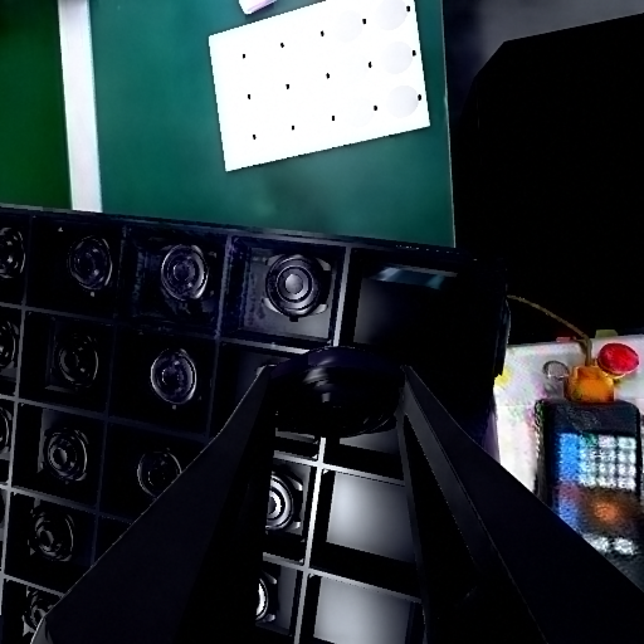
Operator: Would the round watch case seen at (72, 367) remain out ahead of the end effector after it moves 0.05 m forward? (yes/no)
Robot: Yes
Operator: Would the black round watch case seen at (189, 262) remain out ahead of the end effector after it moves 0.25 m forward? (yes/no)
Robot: No
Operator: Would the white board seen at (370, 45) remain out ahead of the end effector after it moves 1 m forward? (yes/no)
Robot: No
